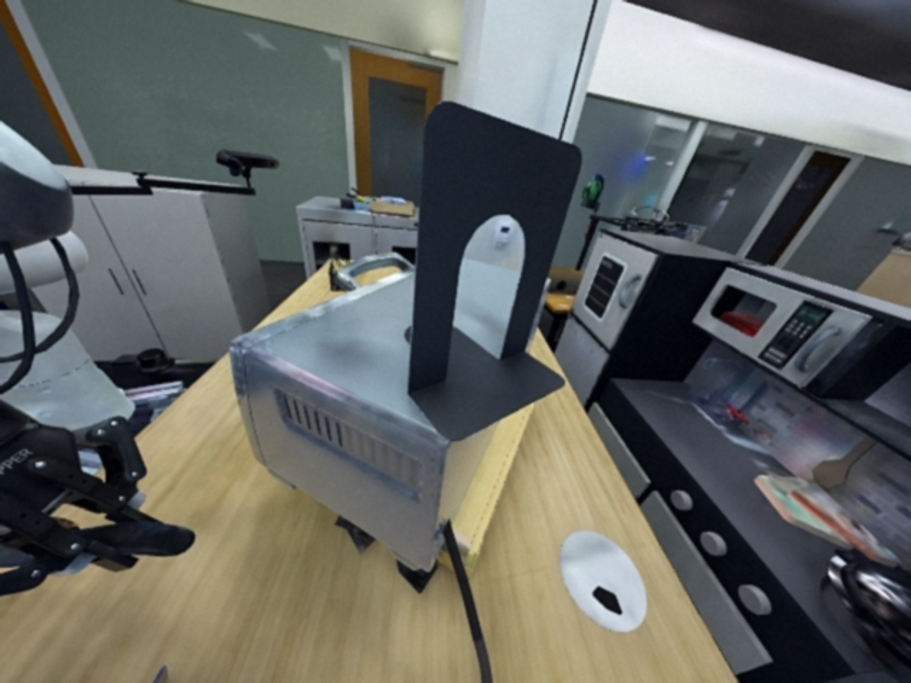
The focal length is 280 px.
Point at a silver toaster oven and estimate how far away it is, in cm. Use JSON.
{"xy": [357, 424], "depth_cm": 19.4}
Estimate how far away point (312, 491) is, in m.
0.287
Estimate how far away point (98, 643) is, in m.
0.248
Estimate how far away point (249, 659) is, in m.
0.250
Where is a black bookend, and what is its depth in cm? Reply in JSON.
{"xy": [457, 403], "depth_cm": 19.0}
